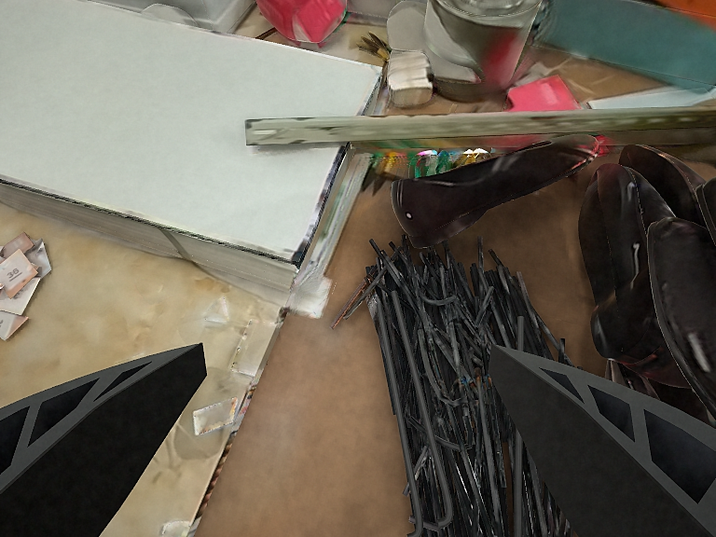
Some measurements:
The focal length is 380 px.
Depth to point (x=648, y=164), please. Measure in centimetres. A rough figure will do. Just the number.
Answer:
38
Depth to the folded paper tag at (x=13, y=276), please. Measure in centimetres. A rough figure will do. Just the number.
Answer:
38
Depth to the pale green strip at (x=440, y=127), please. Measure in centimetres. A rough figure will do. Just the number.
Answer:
39
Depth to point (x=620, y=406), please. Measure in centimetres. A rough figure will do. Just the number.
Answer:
8
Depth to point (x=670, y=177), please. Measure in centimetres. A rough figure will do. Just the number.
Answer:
35
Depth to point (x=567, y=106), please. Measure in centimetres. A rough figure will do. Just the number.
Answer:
49
